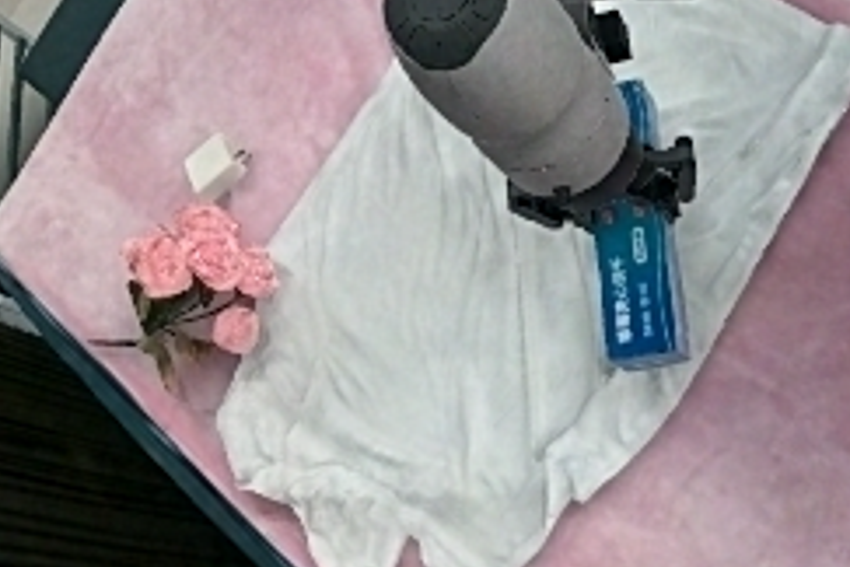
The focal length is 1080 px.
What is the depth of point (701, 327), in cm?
81.6
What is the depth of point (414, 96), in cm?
100.3
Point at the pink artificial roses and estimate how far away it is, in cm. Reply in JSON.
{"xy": [201, 257], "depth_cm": 93.8}
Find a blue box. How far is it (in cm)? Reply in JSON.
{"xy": [634, 309], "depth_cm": 75.7}
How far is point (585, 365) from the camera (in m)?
0.849
